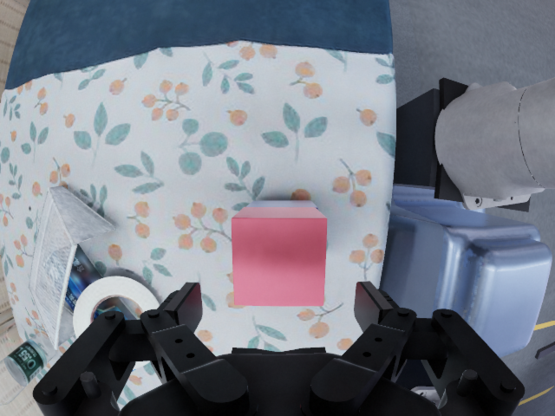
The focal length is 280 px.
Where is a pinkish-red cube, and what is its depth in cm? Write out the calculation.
Location: (284, 266)
Opposite edges: (232, 256), (325, 256)
Size in the image = 325 - 232 = 93 px
Real size ≈ 6.9 cm
Distance = focal length * real size / size in the image = 280 * 6.9 / 93 = 20.8 cm
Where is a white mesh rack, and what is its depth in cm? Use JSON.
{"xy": [59, 247], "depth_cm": 27.1}
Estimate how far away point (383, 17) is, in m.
0.305
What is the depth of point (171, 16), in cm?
30.8
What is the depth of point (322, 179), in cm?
33.2
